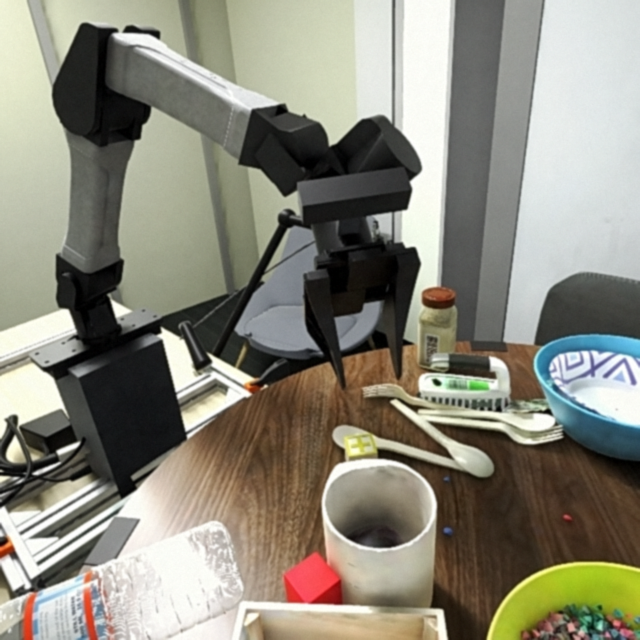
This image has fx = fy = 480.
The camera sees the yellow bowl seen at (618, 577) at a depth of 315 millimetres.
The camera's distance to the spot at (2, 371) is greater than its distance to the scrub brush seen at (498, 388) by 652 millimetres.
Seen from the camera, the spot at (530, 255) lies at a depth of 1992 millimetres.
